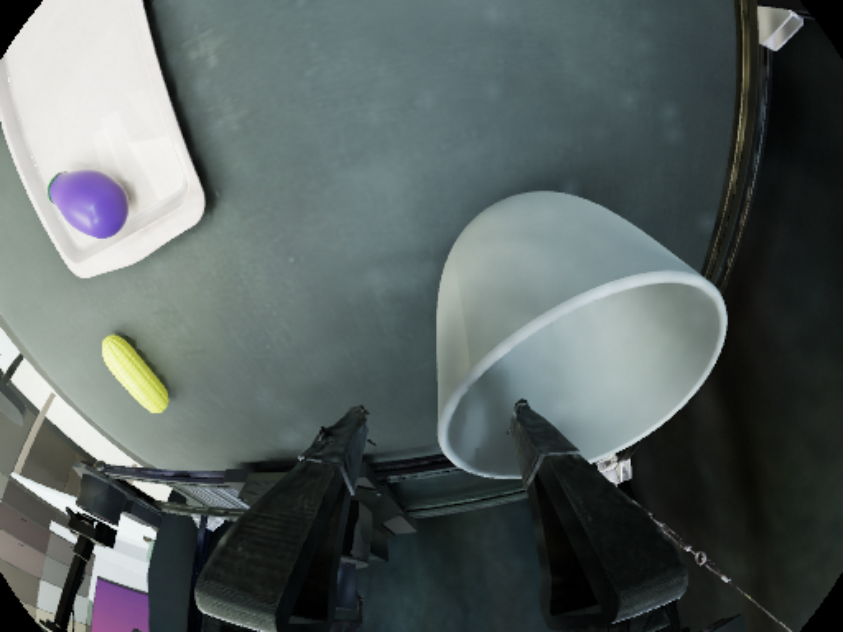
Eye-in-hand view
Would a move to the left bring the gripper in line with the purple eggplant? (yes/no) Yes
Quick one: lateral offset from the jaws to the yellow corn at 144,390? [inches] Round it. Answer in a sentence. The side offset from the fingertips to the yellow corn at 144,390 works out to 10 in left.
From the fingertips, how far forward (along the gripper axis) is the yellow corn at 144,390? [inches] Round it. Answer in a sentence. The fingertips would draw level with the yellow corn at 144,390 after a forward move of 2 in.
